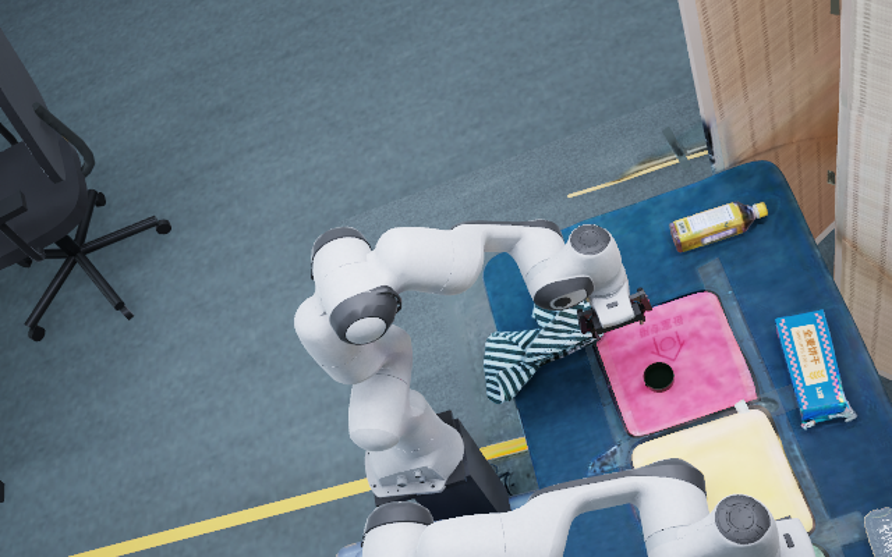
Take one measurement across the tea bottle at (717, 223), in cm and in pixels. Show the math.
Physical size ≈ 19.6 cm
Endpoints: (673, 238), (757, 210)
Size in pixels = √((757 - 673)² + (238 - 210)²) = 89 px
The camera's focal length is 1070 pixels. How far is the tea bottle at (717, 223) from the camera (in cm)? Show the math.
Depth = focal length · physical size / size in pixels = 1070 · 19.6 / 89 = 235.6 cm
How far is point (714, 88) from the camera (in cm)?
231.2
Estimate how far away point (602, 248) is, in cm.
188.4
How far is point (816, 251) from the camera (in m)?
2.325
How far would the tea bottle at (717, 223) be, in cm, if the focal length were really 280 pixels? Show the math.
Depth = focal length · physical size / size in pixels = 280 · 19.6 / 89 = 61.7 cm
